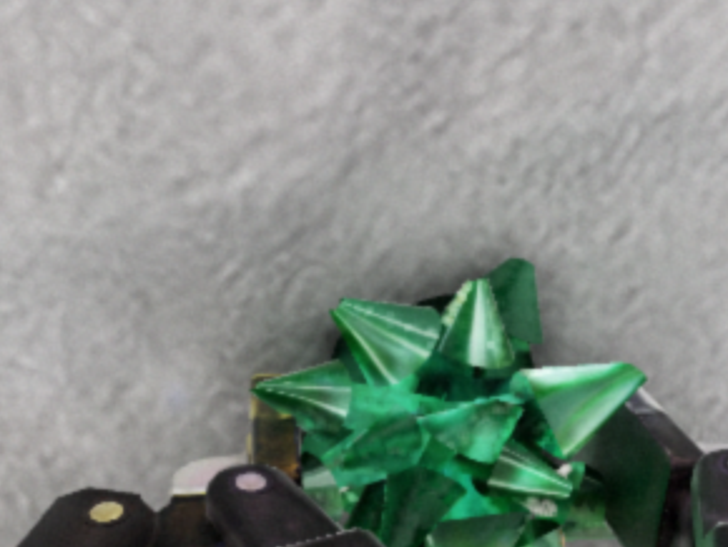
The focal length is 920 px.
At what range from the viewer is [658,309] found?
0.17m

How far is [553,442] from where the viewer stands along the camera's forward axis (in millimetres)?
156

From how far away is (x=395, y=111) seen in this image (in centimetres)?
15.2

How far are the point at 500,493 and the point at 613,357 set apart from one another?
3.6 cm

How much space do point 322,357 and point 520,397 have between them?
0.04 meters

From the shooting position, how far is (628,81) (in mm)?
156

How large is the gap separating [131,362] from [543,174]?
0.255 feet

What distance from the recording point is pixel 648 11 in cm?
15.3

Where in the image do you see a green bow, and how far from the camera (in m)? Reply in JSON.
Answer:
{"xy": [425, 397], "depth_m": 0.162}

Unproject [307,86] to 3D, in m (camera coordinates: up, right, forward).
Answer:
(0.029, -0.009, 0.149)

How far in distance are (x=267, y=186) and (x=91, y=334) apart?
0.132 ft

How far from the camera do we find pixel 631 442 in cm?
14.7

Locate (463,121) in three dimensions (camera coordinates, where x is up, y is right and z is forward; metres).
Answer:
(0.024, 0.016, 0.155)

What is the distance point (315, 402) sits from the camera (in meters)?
0.14

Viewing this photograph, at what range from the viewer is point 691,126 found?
0.16 metres
